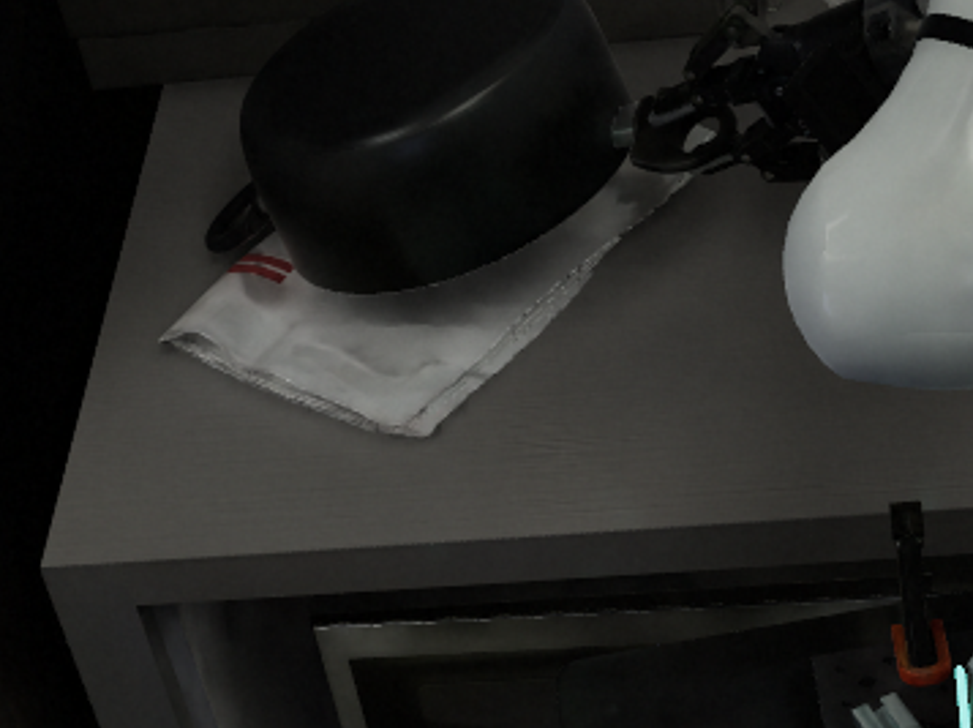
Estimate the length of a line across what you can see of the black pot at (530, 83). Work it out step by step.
Physical span ≈ 30.4 cm
Edges: (243, 143), (733, 143)
Apparent span = 733 - 243 = 490 px
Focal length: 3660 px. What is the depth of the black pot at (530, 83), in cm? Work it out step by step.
Distance from the camera = focal length * physical span / apparent span = 3660 * 30.4 / 490 = 227.1 cm
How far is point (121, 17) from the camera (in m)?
2.539
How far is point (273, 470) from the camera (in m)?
2.263
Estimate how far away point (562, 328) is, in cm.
231.1
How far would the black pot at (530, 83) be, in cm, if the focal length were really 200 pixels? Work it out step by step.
Distance from the camera = focal length * physical span / apparent span = 200 * 30.4 / 490 = 12.4 cm
